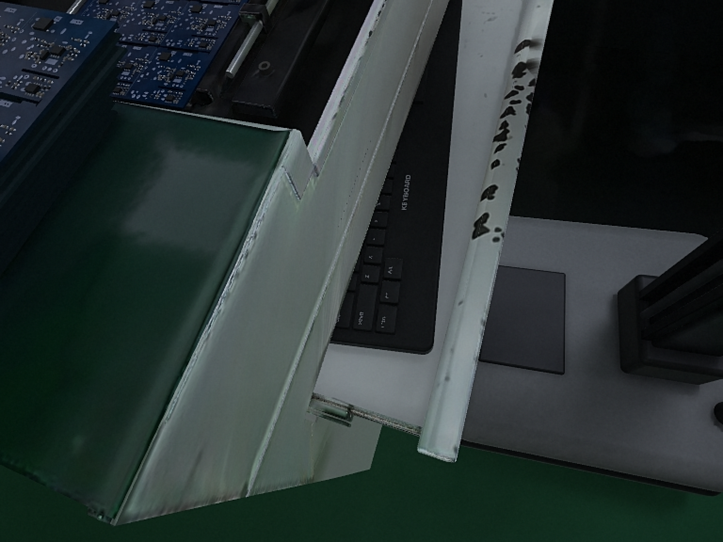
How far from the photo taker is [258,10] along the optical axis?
285 millimetres

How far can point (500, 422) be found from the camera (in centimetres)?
72.2

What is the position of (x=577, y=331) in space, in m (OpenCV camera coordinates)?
(0.399, 0.112, 0.768)

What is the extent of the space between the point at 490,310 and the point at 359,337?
51.3cm

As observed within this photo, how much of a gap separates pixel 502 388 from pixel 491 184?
0.483m

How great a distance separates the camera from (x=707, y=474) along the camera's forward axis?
25.89 inches

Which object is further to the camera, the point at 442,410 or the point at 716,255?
the point at 716,255

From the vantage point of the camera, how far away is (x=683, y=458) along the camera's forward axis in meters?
0.666

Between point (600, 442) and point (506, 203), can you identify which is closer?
point (506, 203)

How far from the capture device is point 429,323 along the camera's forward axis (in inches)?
13.65

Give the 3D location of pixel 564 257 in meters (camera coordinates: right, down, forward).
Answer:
(0.405, -0.027, 0.829)

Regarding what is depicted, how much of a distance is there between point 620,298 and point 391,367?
0.610m

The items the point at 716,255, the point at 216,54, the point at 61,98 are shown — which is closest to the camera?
the point at 61,98

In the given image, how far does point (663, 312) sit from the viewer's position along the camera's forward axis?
0.640 meters

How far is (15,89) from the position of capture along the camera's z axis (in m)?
0.172

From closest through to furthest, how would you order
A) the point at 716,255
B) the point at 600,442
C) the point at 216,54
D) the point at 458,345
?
the point at 216,54
the point at 458,345
the point at 716,255
the point at 600,442

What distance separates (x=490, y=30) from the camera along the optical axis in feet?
1.643

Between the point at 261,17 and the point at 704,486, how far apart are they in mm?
900

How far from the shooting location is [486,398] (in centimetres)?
74.1

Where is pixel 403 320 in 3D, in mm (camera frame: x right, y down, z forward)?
(35, 42, 351)

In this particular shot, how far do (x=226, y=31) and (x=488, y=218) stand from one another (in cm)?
25.1

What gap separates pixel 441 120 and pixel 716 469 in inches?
27.80

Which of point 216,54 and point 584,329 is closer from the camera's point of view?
point 216,54
